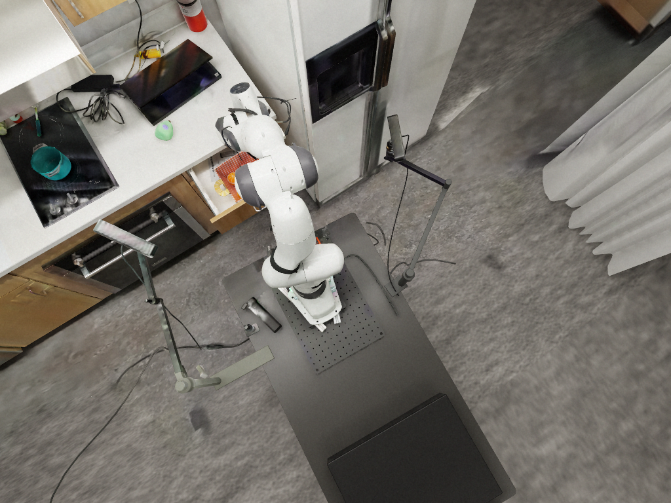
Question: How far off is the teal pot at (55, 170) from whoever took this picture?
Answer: Roughly 5.3 feet

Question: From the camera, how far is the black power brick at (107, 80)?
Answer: Roughly 5.8 feet

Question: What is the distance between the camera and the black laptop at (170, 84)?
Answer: Roughly 5.5 feet

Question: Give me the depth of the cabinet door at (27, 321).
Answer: Roughly 6.8 feet

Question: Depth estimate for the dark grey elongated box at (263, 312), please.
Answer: Roughly 5.4 feet

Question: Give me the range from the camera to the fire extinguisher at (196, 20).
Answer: Roughly 5.9 feet

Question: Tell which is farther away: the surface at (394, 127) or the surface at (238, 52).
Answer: The surface at (238, 52)

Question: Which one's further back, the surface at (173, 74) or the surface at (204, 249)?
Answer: The surface at (204, 249)

